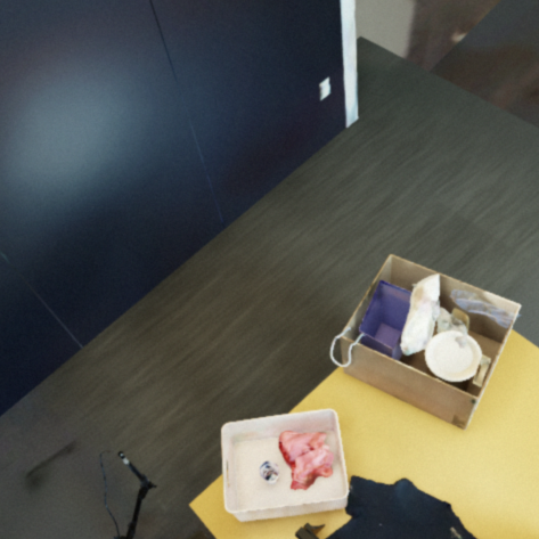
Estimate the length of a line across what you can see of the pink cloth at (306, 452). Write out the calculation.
Real size: about 16.1 cm
Opposite edges: (300, 433), (315, 480)
Size in the image = sqrt((315 - 300)^2 + (480 - 433)^2) = 49 px
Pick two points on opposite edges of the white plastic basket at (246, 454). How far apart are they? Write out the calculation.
Real size: about 40.9 cm
Opposite edges: (222, 473), (343, 457)
Size in the image = sqrt((343 - 222)^2 + (473 - 457)^2) = 122 px
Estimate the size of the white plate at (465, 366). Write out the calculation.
Real size: about 17.2 cm
Opposite edges: (426, 346), (478, 365)
Size in the image = sqrt((478 - 426)^2 + (365 - 346)^2) = 55 px
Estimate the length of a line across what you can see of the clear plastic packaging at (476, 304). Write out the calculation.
Real size: about 20.6 cm
Opposite edges: (451, 293), (511, 320)
Size in the image = sqrt((511 - 451)^2 + (320 - 293)^2) = 66 px
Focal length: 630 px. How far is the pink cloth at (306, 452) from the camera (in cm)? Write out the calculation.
Depth = focal length * real size / size in the image = 630 * 16.1 / 49 = 207.0 cm
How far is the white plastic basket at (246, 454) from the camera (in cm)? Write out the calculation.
Depth = focal length * real size / size in the image = 630 * 40.9 / 122 = 211.2 cm
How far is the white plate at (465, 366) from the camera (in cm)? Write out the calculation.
Depth = focal length * real size / size in the image = 630 * 17.2 / 55 = 197.0 cm
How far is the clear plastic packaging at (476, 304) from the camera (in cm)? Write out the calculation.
Depth = focal length * real size / size in the image = 630 * 20.6 / 66 = 196.6 cm
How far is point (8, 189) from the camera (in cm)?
249.0
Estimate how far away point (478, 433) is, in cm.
209.2
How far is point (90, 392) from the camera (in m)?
3.213
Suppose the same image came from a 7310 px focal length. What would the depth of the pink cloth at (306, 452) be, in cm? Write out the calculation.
Depth = focal length * real size / size in the image = 7310 * 16.1 / 49 = 2401.9 cm
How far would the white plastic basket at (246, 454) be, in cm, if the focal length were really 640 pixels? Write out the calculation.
Depth = focal length * real size / size in the image = 640 * 40.9 / 122 = 214.6 cm
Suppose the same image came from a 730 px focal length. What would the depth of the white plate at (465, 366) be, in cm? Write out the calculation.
Depth = focal length * real size / size in the image = 730 * 17.2 / 55 = 228.3 cm
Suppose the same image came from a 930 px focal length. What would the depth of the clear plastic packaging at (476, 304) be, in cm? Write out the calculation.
Depth = focal length * real size / size in the image = 930 * 20.6 / 66 = 290.3 cm
